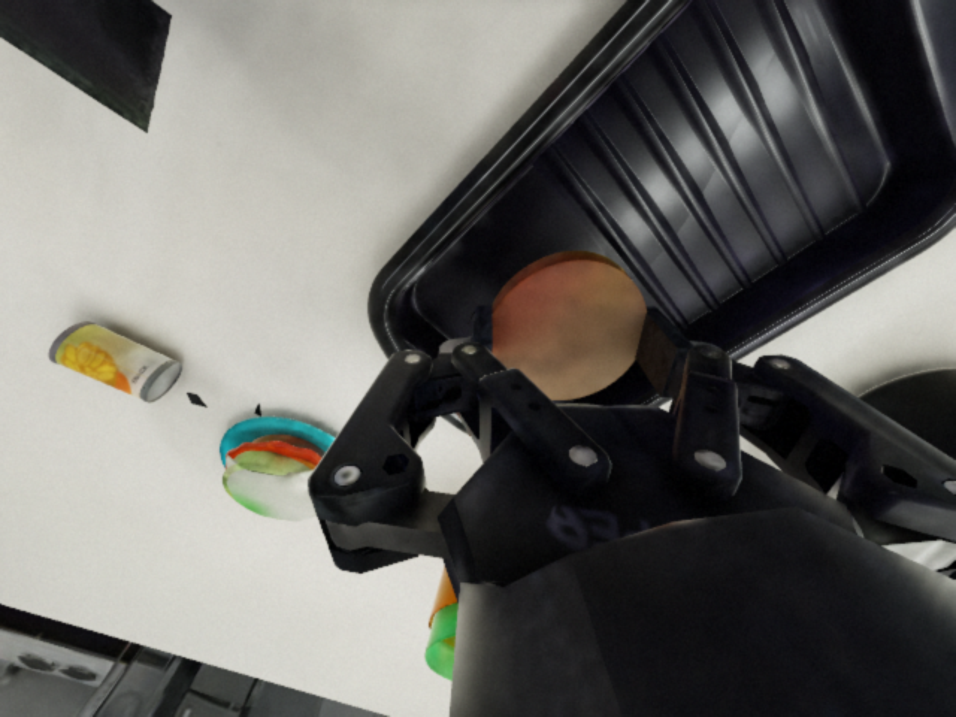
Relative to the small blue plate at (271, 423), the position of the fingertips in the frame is higher.
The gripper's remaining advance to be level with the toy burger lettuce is 0.2 in.
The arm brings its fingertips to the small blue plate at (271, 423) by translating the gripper 7.0 in to the left, 3.6 in down and 1.2 in forward.
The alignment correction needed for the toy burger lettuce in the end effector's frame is 6.6 in to the left and 4.2 in down.
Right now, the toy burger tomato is 7.7 in from the gripper tips.
